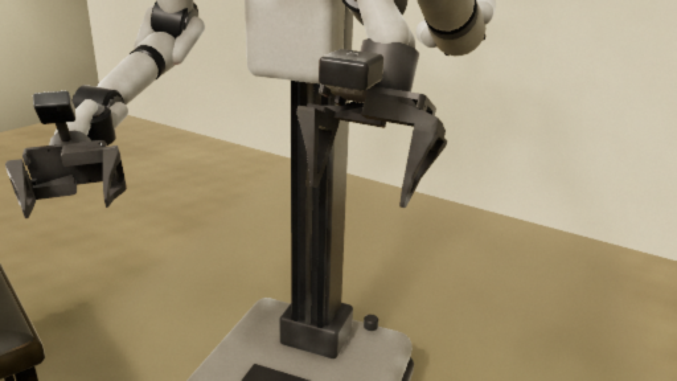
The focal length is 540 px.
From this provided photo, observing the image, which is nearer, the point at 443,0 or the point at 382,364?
the point at 443,0

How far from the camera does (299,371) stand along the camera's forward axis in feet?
4.314

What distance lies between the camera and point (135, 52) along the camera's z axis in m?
0.971

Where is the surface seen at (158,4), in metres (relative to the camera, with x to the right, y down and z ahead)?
(-0.341, -0.351, 1.028)

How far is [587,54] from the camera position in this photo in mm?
2157

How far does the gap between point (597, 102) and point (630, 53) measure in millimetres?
217

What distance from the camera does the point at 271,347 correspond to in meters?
1.390

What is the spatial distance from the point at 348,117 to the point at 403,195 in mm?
106

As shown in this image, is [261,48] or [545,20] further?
[545,20]

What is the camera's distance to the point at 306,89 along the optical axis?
1.124 meters

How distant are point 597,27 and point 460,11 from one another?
1782 mm

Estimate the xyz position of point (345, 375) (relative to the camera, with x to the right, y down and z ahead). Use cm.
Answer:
(1.7, 44.4, 130.8)

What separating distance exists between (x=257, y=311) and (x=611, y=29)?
1.688 m

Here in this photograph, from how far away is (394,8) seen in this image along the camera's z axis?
19.56 inches

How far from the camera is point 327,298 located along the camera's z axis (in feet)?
4.291

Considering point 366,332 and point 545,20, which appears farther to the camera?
point 545,20

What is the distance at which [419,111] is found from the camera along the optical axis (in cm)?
47.9

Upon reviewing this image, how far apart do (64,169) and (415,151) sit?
20.45 inches

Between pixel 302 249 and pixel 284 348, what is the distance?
29.0 centimetres

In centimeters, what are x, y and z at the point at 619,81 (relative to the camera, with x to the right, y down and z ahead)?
(109.9, -42.7, 212.7)

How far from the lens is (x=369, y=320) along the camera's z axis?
4.770ft

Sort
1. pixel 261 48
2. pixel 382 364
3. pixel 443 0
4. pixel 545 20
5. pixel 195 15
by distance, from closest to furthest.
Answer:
pixel 443 0 → pixel 261 48 → pixel 195 15 → pixel 382 364 → pixel 545 20

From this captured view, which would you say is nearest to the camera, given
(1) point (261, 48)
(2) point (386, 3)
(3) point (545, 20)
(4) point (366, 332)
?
(2) point (386, 3)
